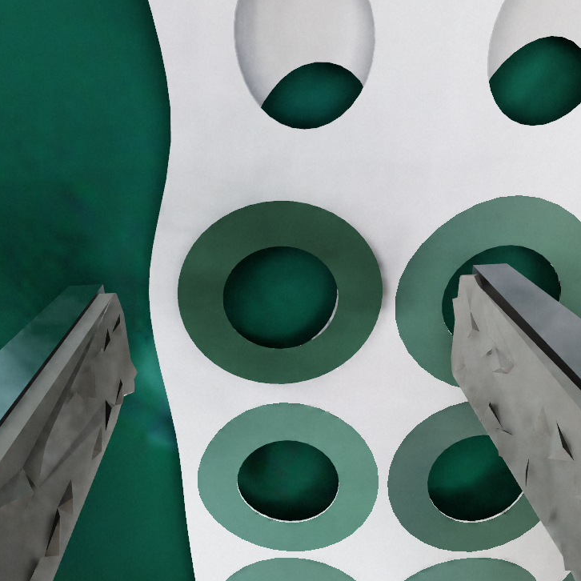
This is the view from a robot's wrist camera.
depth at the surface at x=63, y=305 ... 0.06 m
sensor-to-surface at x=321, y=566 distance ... 0.10 m
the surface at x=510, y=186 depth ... 0.08 m
